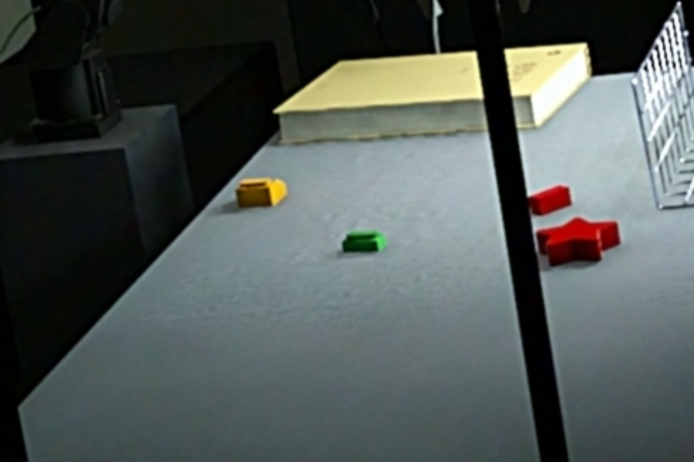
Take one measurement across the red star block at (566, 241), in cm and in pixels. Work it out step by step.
True span: about 6.1 cm
Edges: (537, 245), (619, 235)
Span in pixels = sqrt((619 - 537)^2 + (245 - 235)^2) = 83 px
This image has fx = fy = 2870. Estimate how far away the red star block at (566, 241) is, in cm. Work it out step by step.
Distance from the camera = focal length * true span / span in pixels = 2870 * 6.1 / 83 = 210.9 cm
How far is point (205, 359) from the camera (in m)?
1.986
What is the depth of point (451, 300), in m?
2.040
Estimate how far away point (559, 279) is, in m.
2.054
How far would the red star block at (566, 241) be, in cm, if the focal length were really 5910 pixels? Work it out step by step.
Distance from the camera = focal length * true span / span in pixels = 5910 * 6.1 / 83 = 434.3 cm
